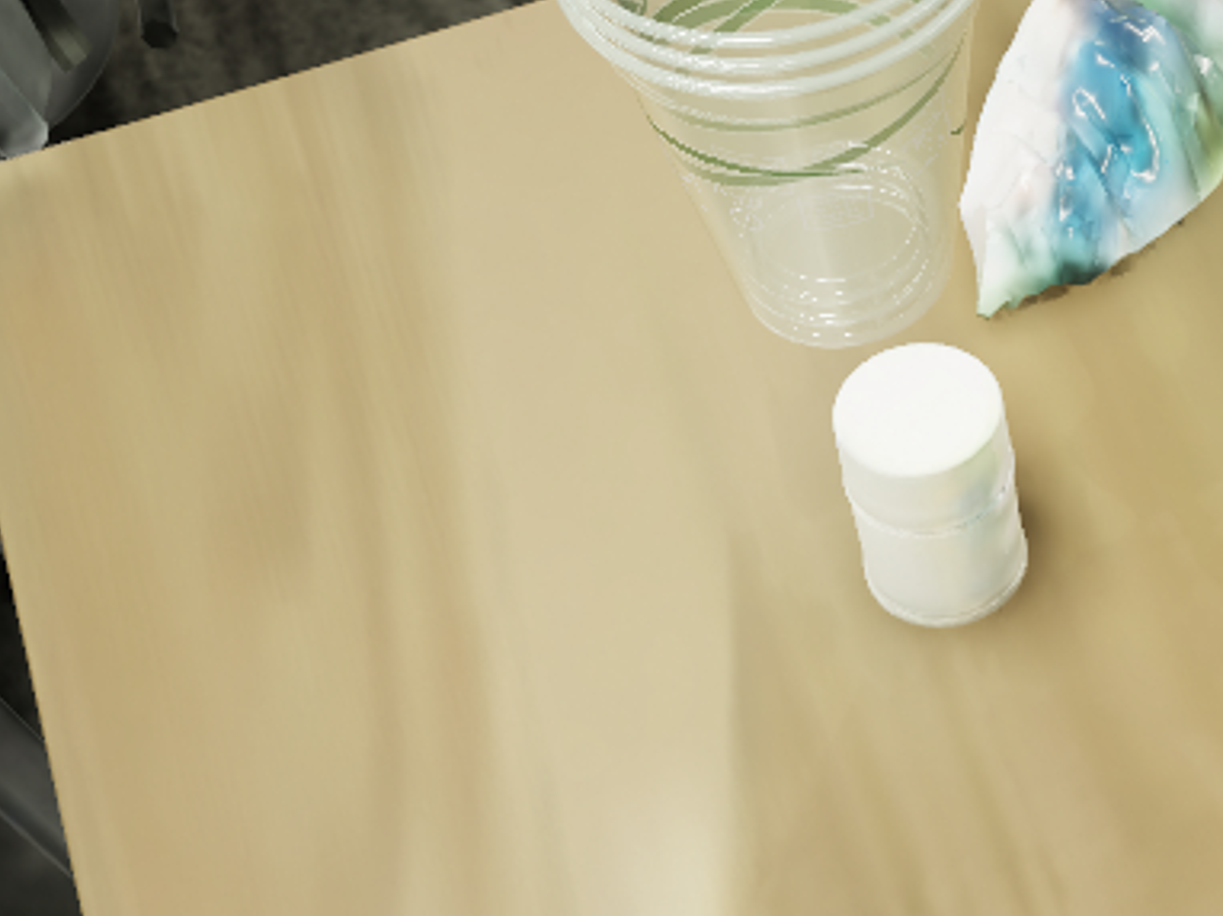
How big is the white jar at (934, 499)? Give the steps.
True size ≈ 6.2 cm
Edge pixels: (904, 346), (959, 624)
Apparent size = √((959 - 904)² + (624 - 346)²) = 283 px
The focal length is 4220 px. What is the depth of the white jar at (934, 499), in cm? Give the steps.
Depth = focal length · true size / apparent size = 4220 · 6.2 / 283 = 92.5 cm
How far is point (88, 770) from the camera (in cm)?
88.9
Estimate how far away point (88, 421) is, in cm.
94.5
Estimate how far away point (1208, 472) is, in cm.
90.5
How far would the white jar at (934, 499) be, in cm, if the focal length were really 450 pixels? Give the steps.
Depth = focal length · true size / apparent size = 450 · 6.2 / 283 = 9.9 cm
